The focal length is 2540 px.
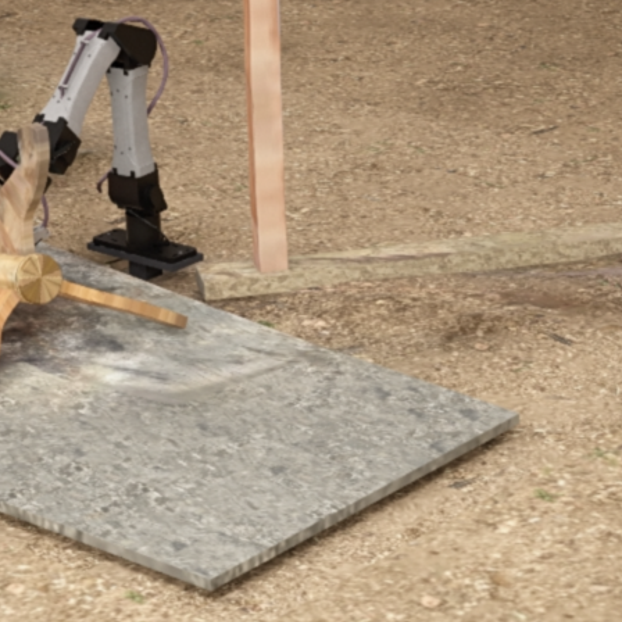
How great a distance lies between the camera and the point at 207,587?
3.29 meters

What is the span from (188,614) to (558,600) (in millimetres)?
478

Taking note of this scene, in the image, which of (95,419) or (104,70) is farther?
(104,70)

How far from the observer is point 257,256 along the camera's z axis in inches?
171.67

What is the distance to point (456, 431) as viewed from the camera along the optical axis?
3.71 m

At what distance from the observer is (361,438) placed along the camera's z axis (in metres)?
3.69

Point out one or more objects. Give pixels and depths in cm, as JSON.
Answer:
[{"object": "pale wooden board", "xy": [519, 251], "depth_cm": 444.1}, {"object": "reddish brown wooden post", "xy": [271, 236], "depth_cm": 433.9}]

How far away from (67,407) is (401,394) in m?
0.50

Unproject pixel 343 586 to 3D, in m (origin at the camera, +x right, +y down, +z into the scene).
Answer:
(0.043, 0.361, 3.336)

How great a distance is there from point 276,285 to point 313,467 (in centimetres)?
80.5

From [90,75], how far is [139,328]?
1.474 ft

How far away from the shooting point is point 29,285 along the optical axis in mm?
3994

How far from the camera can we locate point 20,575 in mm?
3397

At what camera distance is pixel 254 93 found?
424.2 cm

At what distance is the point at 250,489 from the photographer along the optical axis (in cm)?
353.5

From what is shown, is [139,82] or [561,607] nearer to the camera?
[561,607]

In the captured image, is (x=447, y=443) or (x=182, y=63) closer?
(x=447, y=443)

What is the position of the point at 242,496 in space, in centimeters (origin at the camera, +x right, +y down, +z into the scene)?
(-9.5, 25.6, 351.5)
